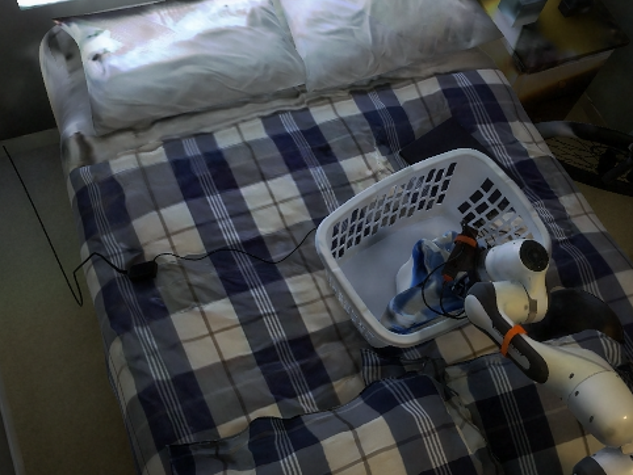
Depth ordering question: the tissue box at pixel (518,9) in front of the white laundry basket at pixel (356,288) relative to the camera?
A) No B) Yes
A
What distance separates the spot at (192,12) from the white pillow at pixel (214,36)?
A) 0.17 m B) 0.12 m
B
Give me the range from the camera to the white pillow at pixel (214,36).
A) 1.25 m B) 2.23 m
B
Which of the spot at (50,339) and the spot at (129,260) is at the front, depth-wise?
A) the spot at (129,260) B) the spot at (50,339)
A
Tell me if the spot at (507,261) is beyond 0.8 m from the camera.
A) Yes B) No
A
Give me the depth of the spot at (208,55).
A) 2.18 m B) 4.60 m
A
